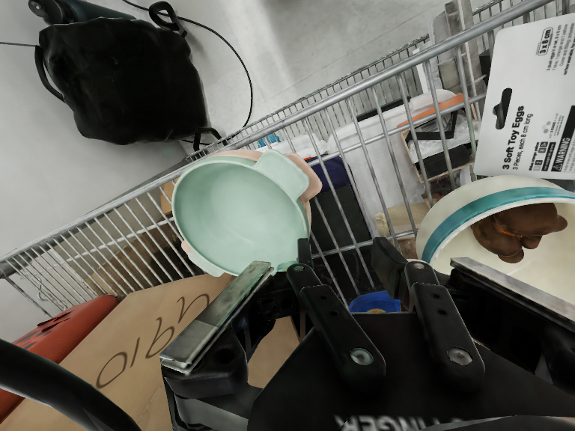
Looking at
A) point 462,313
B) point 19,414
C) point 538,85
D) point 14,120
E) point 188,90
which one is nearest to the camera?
point 462,313

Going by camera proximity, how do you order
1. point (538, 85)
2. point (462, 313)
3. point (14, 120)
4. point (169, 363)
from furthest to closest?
1. point (14, 120)
2. point (538, 85)
3. point (462, 313)
4. point (169, 363)

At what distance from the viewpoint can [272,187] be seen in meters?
0.22

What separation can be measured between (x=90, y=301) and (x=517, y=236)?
1.752 feet

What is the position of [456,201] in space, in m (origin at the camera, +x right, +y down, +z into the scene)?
(0.135, -0.011, 0.204)

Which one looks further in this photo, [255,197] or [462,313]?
[255,197]

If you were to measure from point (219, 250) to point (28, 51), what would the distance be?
85.8 cm

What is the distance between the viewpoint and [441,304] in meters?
0.09

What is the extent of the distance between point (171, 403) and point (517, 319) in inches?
4.71

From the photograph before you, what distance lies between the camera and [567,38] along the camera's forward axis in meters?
0.15

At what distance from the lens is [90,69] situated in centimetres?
64.5

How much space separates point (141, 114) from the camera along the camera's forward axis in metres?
0.72

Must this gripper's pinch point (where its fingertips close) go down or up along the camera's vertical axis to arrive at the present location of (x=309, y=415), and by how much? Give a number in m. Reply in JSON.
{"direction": "down", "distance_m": 0.024}

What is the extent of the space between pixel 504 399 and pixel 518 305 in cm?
4.6

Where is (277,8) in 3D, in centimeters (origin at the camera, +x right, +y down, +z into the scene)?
(-3.1, -63.5, 78.5)

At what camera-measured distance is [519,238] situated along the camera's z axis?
0.677ft

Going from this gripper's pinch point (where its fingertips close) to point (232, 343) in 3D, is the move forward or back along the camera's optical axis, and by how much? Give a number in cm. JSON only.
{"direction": "back", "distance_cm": 8.9}

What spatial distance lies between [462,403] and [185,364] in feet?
0.23

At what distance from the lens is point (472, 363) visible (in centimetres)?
6.5

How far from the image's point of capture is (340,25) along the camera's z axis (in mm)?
774

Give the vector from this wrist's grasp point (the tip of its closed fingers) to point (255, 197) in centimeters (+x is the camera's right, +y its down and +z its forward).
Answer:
(-6.4, -4.1, 6.6)

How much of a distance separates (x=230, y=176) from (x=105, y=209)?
19.6 centimetres

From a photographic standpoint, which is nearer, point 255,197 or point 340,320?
point 340,320

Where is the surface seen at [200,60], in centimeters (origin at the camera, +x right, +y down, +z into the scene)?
(-30.7, -54.4, 89.9)

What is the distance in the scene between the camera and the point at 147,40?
721 mm

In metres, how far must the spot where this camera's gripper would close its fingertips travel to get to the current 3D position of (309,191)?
0.06

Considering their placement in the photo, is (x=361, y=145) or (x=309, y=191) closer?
(x=309, y=191)
